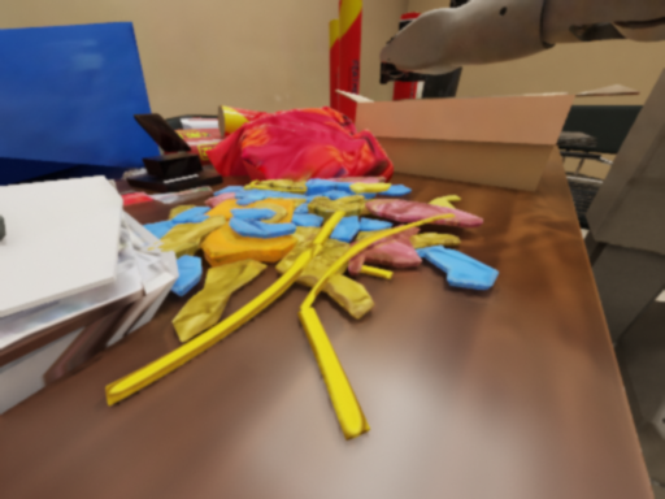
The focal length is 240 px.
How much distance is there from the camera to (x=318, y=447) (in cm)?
9.8

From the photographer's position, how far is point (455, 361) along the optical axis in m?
0.130

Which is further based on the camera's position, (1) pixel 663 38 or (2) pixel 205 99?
(2) pixel 205 99

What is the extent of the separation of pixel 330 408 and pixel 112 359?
12.2cm

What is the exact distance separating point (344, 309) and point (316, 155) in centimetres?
29.1

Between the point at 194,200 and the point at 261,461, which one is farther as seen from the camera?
the point at 194,200

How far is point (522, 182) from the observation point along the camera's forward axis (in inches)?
14.92

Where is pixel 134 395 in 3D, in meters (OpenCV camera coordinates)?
(-0.095, 0.070, 0.117)

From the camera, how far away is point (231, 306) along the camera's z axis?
16.8cm

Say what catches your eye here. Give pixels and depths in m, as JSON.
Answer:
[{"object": "balloon", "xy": [357, 307], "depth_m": 0.154}]

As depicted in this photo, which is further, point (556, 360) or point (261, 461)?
point (556, 360)

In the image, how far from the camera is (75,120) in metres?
0.409

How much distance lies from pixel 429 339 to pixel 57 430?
0.180m

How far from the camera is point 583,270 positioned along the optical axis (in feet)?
0.653

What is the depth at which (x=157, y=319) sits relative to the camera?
0.521 feet

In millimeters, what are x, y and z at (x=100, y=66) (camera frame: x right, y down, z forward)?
(-392, -309, 414)

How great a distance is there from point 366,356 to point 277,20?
173.7 cm

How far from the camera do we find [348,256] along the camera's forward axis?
0.196 metres
